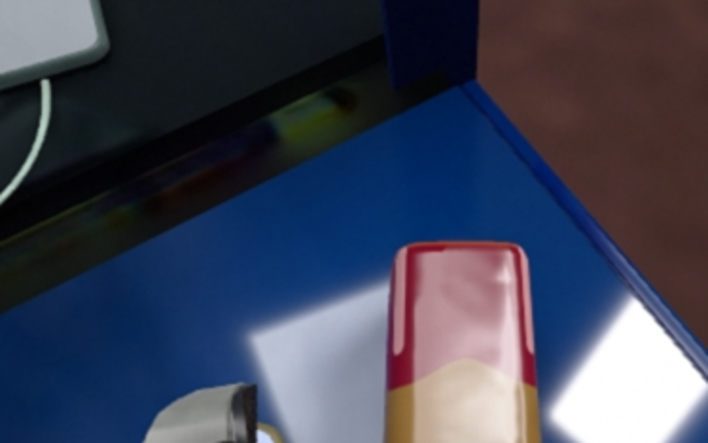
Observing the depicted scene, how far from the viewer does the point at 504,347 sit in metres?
0.209

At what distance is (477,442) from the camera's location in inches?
7.67

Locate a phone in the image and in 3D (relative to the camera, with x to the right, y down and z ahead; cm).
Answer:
(4, 27), at (-19.1, -10.8, 40.1)

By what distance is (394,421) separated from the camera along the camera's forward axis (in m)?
0.205

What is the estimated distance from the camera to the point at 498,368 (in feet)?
0.674

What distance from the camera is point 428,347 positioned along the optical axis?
212 mm

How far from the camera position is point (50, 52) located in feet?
1.267

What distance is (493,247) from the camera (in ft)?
0.750

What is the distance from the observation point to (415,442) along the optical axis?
198mm
